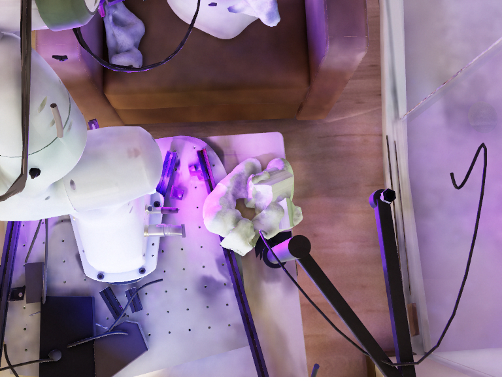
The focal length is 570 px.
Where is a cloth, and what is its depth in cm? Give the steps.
Location: (270, 207)
Edges: (207, 229), (294, 179)
Span in the image = √((294 - 207)² + (229 - 179)²) = 100 px
Physical span ≈ 20.0 cm
Depth = focal length × physical span / span in the image = 570 × 20.0 / 100 = 114.0 cm
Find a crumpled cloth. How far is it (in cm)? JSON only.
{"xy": [270, 10], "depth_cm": 122.3}
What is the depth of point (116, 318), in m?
1.103
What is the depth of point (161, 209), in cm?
108.3
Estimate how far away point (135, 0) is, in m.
1.545
